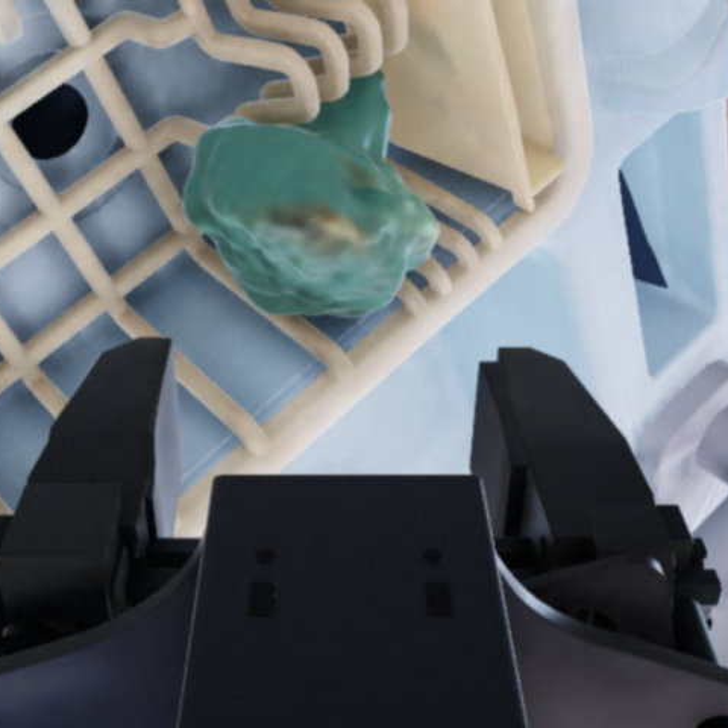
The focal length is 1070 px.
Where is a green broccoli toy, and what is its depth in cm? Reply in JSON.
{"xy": [337, 187], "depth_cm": 20.6}
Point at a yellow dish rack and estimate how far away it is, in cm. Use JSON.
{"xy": [470, 111], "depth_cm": 23.8}
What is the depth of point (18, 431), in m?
0.25
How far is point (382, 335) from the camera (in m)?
0.24
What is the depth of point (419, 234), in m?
0.22
